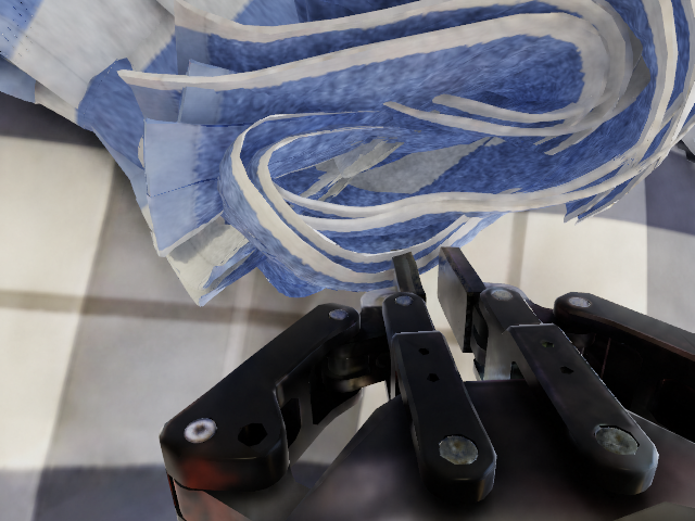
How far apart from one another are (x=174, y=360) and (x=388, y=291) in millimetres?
144

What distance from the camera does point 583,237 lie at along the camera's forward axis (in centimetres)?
27.9

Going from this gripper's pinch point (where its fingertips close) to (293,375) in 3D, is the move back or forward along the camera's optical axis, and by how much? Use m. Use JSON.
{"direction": "back", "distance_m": 0.070}

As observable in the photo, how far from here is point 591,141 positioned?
0.172 meters

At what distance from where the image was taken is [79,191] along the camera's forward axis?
0.235 metres

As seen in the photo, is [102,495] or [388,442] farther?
[102,495]

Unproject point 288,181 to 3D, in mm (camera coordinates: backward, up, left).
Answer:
(-195, 33, 25)

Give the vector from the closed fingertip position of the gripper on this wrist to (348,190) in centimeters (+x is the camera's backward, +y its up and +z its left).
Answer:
(-4.8, 3.8, 2.8)

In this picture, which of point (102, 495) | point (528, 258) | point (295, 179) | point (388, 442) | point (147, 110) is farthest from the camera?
point (528, 258)

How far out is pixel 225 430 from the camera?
8.6 centimetres

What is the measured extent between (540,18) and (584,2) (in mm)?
11

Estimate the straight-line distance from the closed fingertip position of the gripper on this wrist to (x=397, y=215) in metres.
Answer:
0.024

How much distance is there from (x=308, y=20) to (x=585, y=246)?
21.4cm

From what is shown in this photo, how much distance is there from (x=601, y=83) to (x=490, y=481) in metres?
0.117

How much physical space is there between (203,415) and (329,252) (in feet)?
0.230

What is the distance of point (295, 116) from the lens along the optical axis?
14.4 centimetres

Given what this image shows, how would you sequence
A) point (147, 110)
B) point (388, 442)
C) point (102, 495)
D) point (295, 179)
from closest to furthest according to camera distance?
1. point (388, 442)
2. point (147, 110)
3. point (295, 179)
4. point (102, 495)

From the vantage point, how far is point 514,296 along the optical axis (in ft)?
0.418

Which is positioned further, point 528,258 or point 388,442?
point 528,258

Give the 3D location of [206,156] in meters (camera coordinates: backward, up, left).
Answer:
(-0.144, 0.032, 0.043)

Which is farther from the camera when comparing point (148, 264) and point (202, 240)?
point (148, 264)

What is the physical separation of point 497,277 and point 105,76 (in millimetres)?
230

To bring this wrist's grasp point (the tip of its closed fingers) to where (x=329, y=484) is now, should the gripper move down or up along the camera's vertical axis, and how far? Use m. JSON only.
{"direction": "down", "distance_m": 0.032}

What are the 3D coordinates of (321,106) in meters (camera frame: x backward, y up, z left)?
(-0.154, 0.050, 0.008)

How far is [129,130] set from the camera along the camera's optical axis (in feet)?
0.721

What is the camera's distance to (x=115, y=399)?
227 millimetres

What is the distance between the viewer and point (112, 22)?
20.8cm
